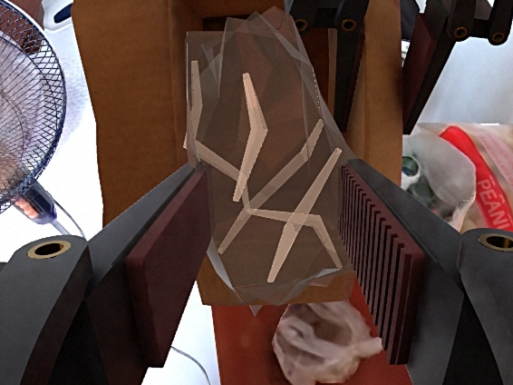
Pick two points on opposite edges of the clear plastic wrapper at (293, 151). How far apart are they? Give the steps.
Real size ≈ 4.3 cm
Opposite edges: (205, 171), (344, 140)
Apparent size = √((344 − 205)² + (171 − 140)²) = 142 px
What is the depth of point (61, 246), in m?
0.049
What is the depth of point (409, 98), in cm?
19.6
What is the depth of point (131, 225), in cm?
7.0
